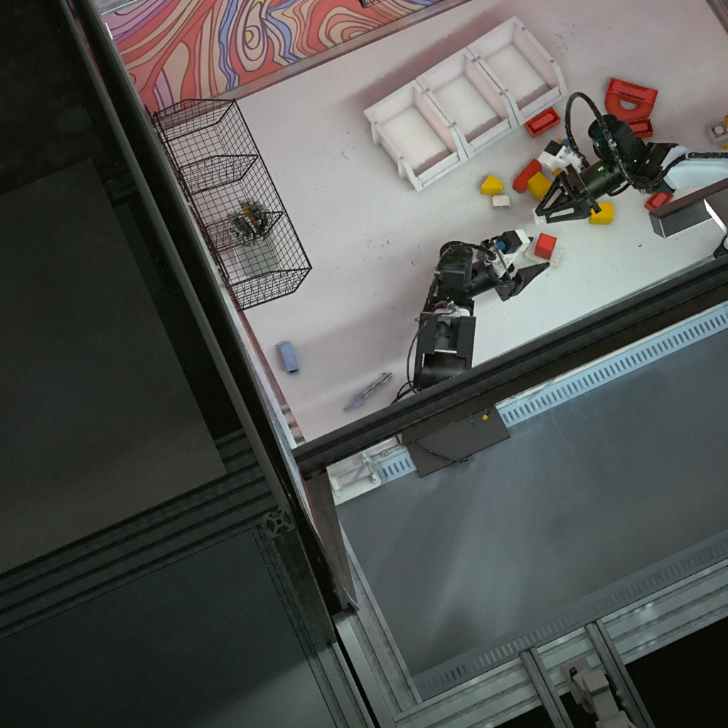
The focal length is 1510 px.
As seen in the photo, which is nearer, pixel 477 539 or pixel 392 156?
pixel 477 539

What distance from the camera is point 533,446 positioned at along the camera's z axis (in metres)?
2.753

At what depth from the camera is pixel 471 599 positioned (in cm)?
266.8

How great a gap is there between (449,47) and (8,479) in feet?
3.938

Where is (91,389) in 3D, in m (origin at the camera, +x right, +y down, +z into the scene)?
(-0.507, 0.047, 2.812)

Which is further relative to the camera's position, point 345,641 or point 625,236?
point 625,236

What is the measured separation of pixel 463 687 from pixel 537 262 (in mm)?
805

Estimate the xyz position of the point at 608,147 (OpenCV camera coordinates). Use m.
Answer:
(0.427, -0.377, 2.637)

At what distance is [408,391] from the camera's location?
270.6cm

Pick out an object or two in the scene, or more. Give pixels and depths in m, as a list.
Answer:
- black wire basket (180, 176): 2.476 m
- white storage bin (522, 64): 2.992 m
- red toy brick (643, 108): 2.934 m

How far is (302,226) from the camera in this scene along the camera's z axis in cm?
290.1

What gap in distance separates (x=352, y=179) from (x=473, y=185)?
234mm

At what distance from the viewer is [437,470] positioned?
2741mm

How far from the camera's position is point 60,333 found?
284.9cm

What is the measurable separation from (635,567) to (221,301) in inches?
44.51

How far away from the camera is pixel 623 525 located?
2.701 metres

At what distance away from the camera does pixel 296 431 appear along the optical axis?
2785 mm
